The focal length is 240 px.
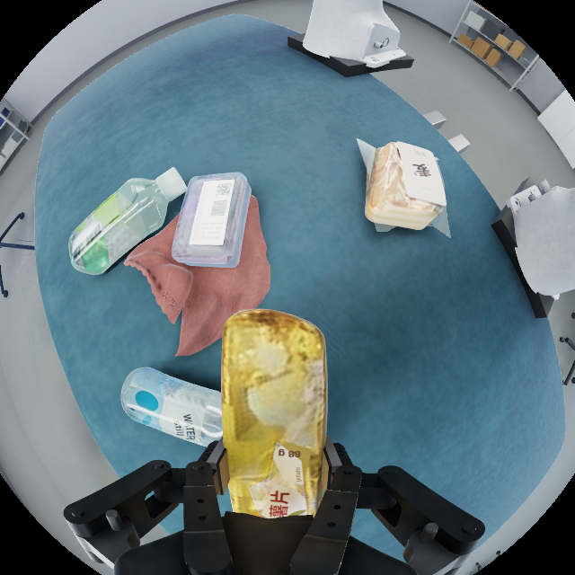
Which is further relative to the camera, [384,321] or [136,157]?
[136,157]

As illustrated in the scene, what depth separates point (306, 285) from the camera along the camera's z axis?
22.6 centimetres

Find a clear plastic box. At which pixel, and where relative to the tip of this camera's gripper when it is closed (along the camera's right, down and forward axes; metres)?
[220, 225], offset (-0.049, -0.151, 0.068)

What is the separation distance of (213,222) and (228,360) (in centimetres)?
12.5

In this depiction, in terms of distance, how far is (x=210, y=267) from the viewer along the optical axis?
0.216 m

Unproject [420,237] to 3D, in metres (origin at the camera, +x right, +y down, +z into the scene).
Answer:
(0.150, -0.057, 0.235)

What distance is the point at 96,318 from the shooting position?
22.0cm

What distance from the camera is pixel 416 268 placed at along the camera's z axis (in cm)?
22.9

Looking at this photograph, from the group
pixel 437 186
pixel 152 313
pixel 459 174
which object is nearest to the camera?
pixel 437 186

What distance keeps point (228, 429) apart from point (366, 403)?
0.157 meters

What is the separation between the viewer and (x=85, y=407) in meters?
0.201

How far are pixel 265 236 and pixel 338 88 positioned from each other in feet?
0.943

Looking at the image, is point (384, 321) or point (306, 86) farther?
point (306, 86)

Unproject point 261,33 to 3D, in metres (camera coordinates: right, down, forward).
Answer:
(-0.060, -0.595, 0.318)

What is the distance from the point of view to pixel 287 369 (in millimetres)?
107

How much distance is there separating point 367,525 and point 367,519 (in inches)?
0.50

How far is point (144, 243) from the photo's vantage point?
210 millimetres

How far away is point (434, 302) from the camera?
22.3 centimetres

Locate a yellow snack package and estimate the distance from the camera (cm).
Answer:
[282, 464], 9.9 cm

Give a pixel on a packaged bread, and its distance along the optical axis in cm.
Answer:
(419, 204), 18.6 cm
